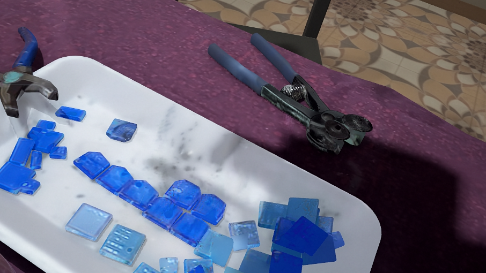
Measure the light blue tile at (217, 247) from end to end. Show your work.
True size ~ 2.0 cm
Edge pixels: (200, 240), (230, 253)
Size in the image = sqrt((230 - 200)**2 + (253 - 240)**2) = 33 px
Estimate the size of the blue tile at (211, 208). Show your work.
True size ~ 2.0 cm
Edge pixels: (197, 201), (223, 214)
Size in the image = sqrt((223 - 197)**2 + (214 - 201)**2) = 29 px
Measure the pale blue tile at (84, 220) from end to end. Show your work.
True size ~ 2.1 cm
Edge pixels: (72, 215), (104, 228)
Size in the image = sqrt((104 - 72)**2 + (228 - 215)**2) = 35 px
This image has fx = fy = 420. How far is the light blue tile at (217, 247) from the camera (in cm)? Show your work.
Distance = focal length * true size / size in the image = 420 * 2.0 / 33 = 25.5 cm
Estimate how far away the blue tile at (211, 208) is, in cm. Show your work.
Distance = focal length * true size / size in the image = 420 * 2.0 / 29 = 29.0 cm
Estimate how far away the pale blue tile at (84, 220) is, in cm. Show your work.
Distance = focal length * true size / size in the image = 420 * 2.1 / 35 = 25.2 cm
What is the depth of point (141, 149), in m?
0.309
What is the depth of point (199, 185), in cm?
29.4
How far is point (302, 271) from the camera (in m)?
0.259
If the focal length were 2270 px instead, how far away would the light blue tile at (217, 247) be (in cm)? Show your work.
Distance = focal length * true size / size in the image = 2270 * 2.0 / 33 = 137.6 cm
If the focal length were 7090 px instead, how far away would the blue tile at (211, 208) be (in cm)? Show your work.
Distance = focal length * true size / size in the image = 7090 * 2.0 / 29 = 489.0 cm
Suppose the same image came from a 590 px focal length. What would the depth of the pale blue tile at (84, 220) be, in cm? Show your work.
Distance = focal length * true size / size in the image = 590 * 2.1 / 35 = 35.4 cm
